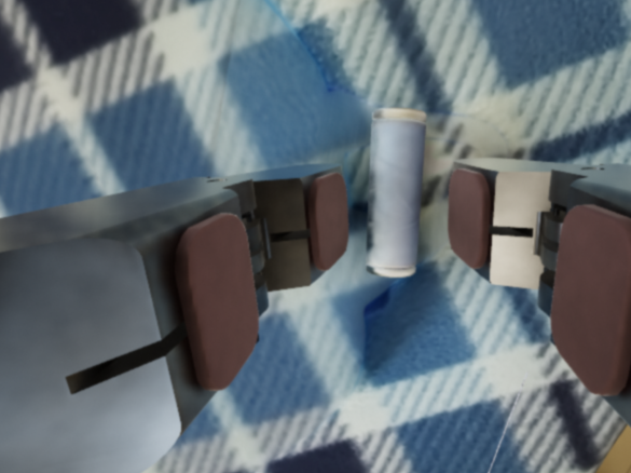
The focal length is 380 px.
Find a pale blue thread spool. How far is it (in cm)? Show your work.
Pixel: (392, 203)
Opposite edges: (391, 277), (399, 108)
Apparent span = √((399 − 391)² + (277 − 108)²) = 169 px
Physical span ≈ 6.3 cm
Depth = focal length × physical span ÷ apparent span = 380 × 6.3 ÷ 169 = 14.2 cm
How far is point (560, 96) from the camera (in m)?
0.152
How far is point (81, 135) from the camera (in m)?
0.167
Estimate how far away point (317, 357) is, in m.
0.179
